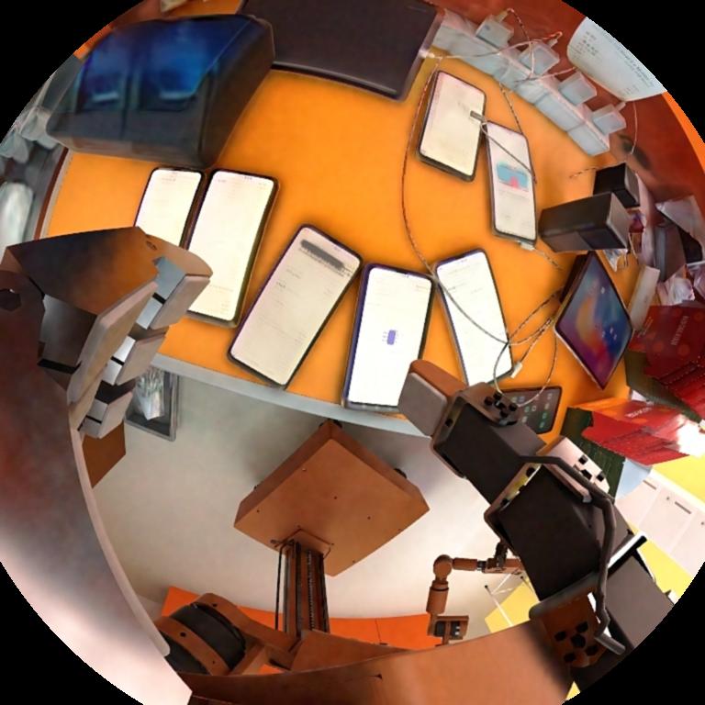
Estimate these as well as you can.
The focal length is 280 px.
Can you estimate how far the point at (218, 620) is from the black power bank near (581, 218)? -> 568 mm.
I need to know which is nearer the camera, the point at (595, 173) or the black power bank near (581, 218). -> The black power bank near (581, 218).
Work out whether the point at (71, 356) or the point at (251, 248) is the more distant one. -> The point at (251, 248).
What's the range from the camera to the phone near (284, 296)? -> 286 mm.
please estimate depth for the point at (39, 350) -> 29 mm.
